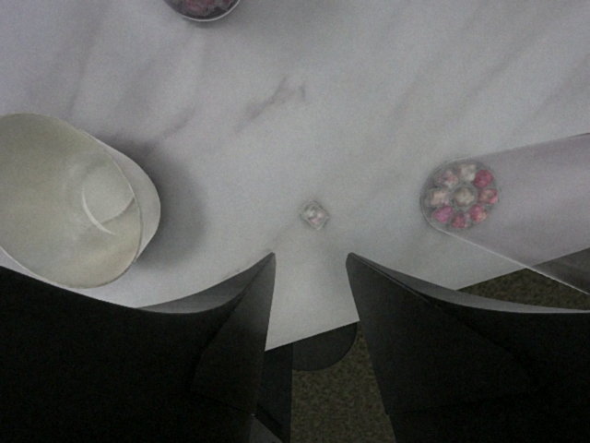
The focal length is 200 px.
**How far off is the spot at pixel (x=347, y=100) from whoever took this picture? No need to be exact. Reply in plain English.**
Seen from the camera, the spot at pixel (x=347, y=100) lies at a depth of 7 inches.

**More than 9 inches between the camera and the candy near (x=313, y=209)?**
No.

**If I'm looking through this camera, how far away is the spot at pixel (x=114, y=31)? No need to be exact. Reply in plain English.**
The scene depth at the spot at pixel (x=114, y=31) is 6 inches.

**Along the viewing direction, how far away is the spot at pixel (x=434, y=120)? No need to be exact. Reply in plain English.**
Relative to the camera, the spot at pixel (x=434, y=120) sits at a depth of 7 inches.

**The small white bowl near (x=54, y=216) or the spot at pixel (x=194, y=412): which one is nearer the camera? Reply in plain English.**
Looking at the small white bowl near (x=54, y=216) and the spot at pixel (x=194, y=412), what sits nearer the lens is the spot at pixel (x=194, y=412).

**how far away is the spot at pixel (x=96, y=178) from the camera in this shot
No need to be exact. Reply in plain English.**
The distance from the camera to the spot at pixel (x=96, y=178) is 7 inches.

